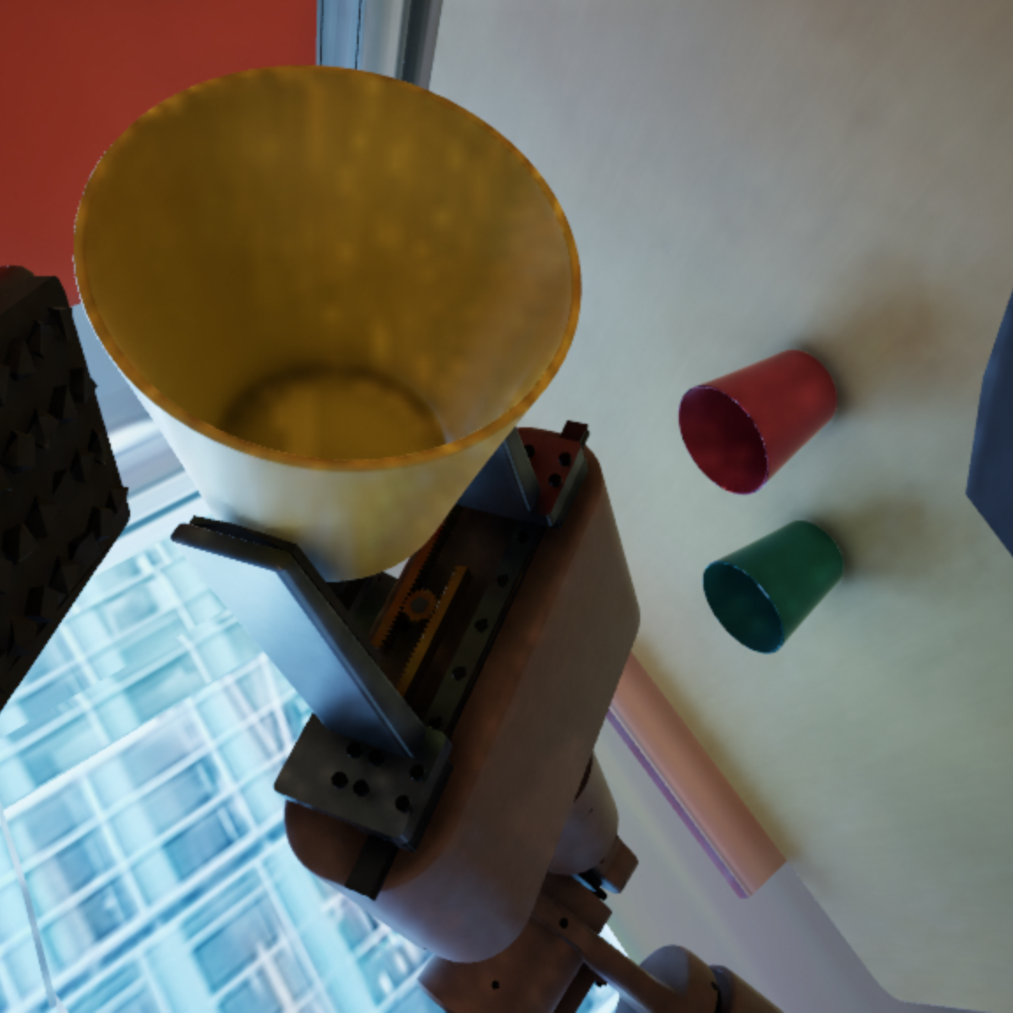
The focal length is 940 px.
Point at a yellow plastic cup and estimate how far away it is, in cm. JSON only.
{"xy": [275, 257], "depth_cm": 18.9}
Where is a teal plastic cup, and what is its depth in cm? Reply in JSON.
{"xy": [757, 574], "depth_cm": 63.5}
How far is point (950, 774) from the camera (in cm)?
70.3
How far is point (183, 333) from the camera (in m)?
0.18
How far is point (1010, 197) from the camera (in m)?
0.45
